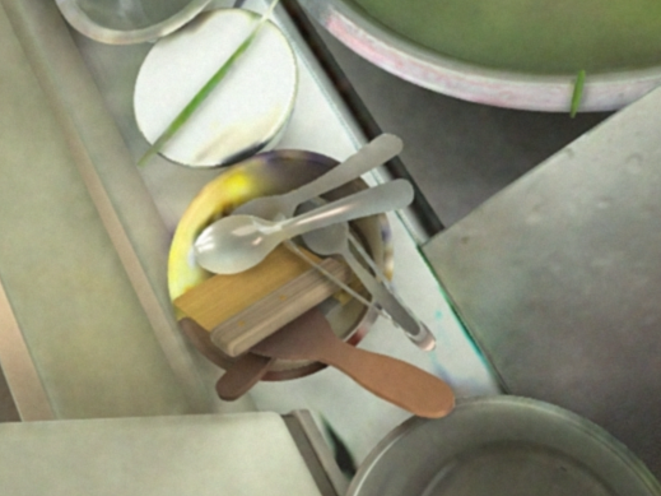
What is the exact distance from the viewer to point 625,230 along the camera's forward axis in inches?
22.56

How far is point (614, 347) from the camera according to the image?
1.851 feet

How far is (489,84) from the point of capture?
651 millimetres

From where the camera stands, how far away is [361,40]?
0.69 metres

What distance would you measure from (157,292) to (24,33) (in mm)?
271

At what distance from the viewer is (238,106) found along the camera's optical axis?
2.045ft

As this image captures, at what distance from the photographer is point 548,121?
0.80 meters

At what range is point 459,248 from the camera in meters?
0.62

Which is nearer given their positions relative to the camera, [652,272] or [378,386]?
[378,386]

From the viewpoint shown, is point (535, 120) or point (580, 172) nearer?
point (580, 172)

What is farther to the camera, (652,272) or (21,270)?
(652,272)

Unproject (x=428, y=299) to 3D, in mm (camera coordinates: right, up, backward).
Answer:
(73, -38, -615)

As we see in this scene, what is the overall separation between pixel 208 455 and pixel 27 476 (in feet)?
0.48

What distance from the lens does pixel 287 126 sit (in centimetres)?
67.5

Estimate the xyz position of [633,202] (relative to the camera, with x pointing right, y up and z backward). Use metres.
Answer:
(0.211, 0.032, -0.574)

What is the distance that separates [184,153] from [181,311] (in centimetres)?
12.4

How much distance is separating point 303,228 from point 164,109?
15.4cm
